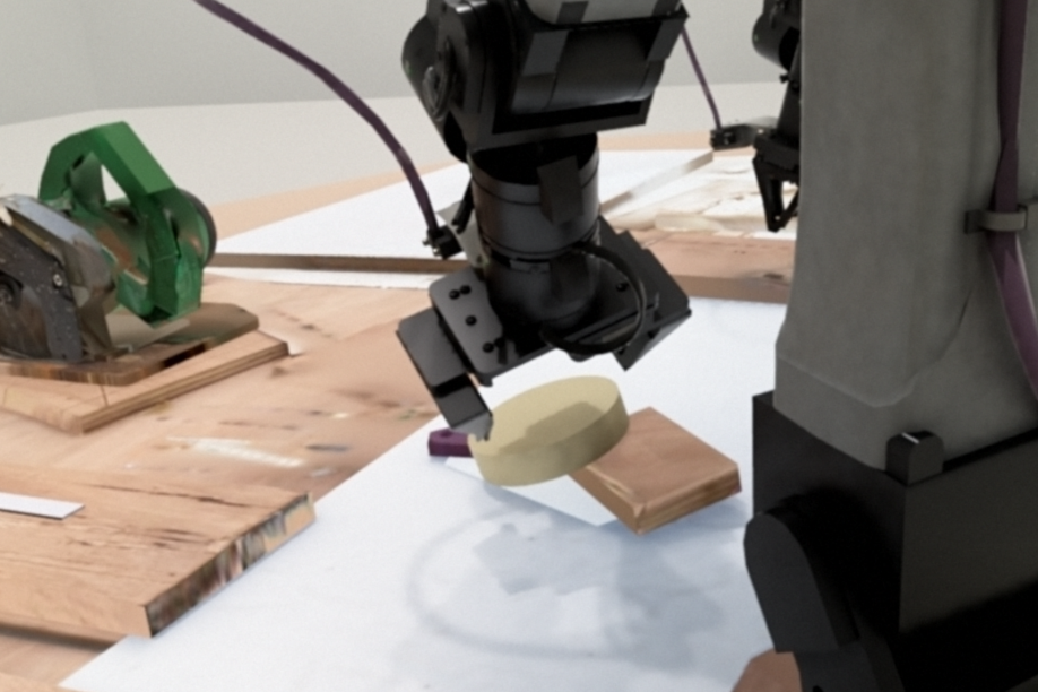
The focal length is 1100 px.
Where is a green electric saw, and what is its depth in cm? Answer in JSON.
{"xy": [83, 310], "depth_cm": 91.6}
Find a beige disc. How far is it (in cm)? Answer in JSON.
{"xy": [552, 417], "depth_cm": 67.7}
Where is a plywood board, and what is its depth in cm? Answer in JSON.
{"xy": [75, 411], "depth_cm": 83.7}
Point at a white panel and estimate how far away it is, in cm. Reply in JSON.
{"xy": [337, 232], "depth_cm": 141.0}
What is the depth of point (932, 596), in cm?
27.4
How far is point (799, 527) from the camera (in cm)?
28.1
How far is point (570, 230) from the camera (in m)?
0.486
